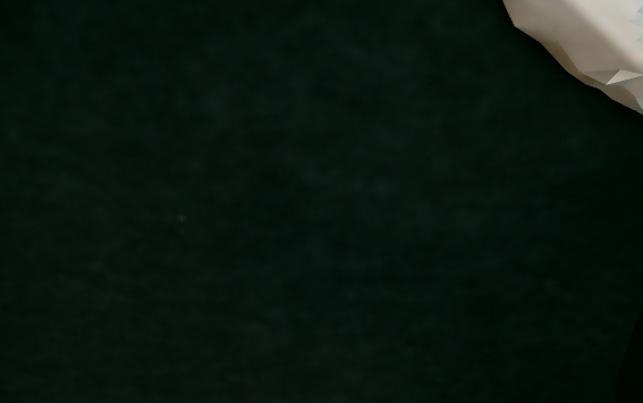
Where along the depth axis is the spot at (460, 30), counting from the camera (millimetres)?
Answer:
roughly 202 millimetres
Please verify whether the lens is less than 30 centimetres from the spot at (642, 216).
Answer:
yes
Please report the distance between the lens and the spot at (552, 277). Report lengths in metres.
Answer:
roughly 0.249 metres
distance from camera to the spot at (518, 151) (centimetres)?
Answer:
roughly 22.3 centimetres
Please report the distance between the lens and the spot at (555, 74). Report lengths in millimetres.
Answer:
roughly 210 millimetres
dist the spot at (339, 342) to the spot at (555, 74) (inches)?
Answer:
roughly 4.9 inches
